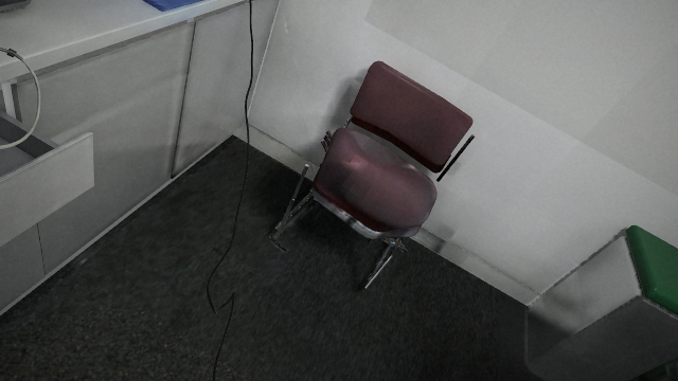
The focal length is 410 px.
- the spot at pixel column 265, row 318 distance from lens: 5.3 ft
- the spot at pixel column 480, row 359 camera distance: 6.1 ft
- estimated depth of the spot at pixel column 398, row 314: 6.2 ft
